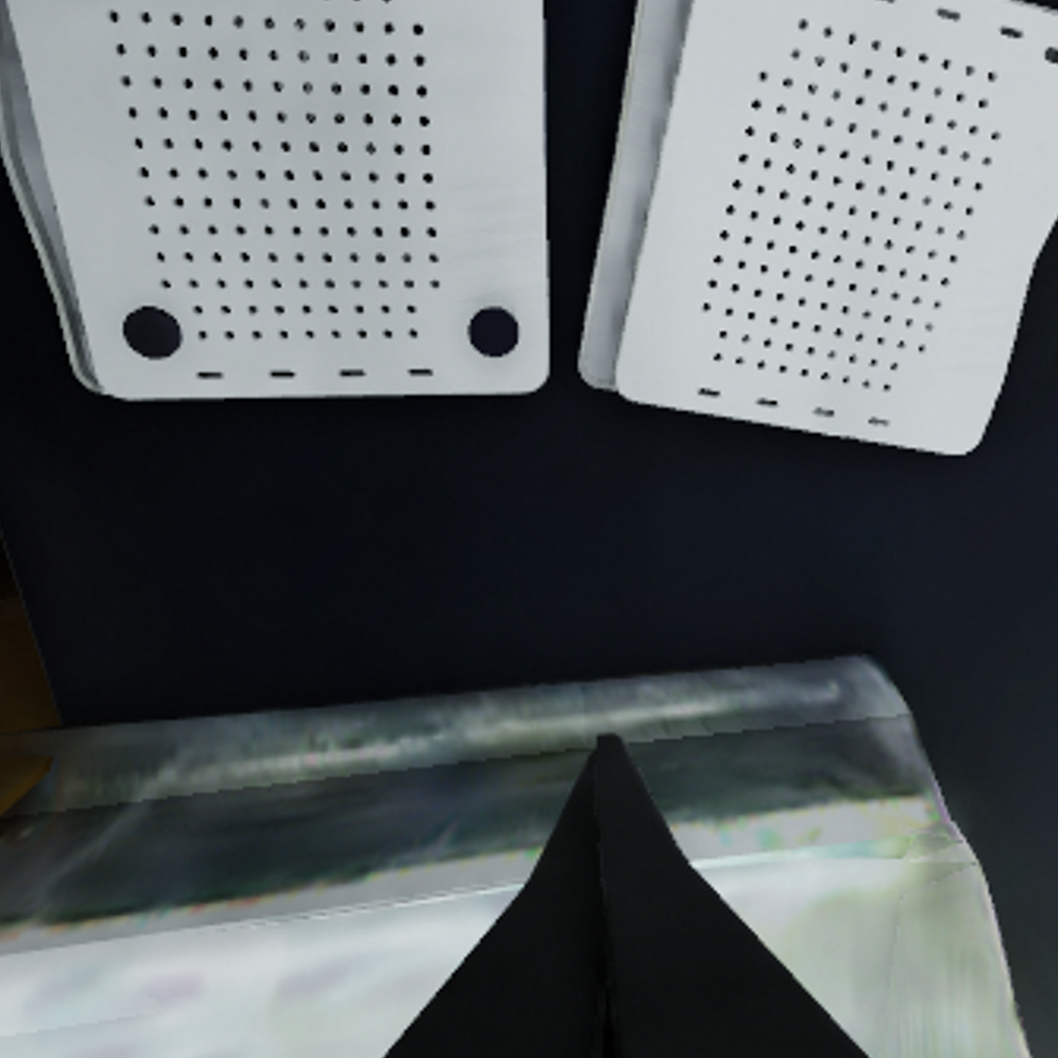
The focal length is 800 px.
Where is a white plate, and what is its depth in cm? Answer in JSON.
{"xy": [481, 206], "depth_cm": 17.8}
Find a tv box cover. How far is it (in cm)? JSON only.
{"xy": [655, 7], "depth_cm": 17.5}
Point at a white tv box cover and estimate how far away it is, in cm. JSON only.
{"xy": [1034, 191], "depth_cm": 19.2}
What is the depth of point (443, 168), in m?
0.173
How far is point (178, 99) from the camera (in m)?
0.161
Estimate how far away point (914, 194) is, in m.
0.188
